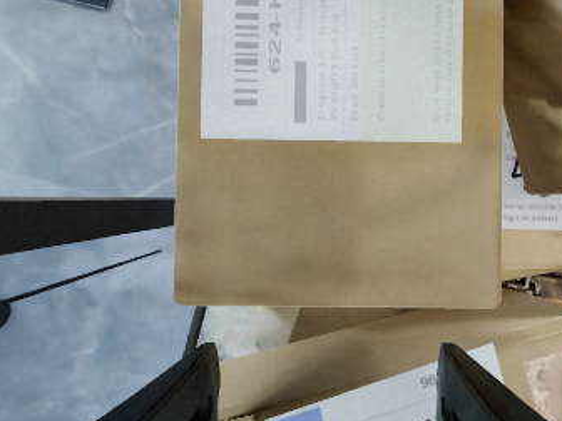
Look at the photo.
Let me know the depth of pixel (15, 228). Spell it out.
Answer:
Three hundred twenty-nine millimetres
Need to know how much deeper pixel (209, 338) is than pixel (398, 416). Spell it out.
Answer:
Three hundred sixty-nine millimetres
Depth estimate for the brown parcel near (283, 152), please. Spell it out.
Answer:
One hundred two millimetres
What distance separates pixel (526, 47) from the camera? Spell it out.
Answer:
One hundred forty-one millimetres
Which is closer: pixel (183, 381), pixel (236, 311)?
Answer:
Pixel (183, 381)
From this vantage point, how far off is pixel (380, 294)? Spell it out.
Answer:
Ninety-nine millimetres
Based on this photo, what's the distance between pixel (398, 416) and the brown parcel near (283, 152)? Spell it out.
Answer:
Ninety-one millimetres
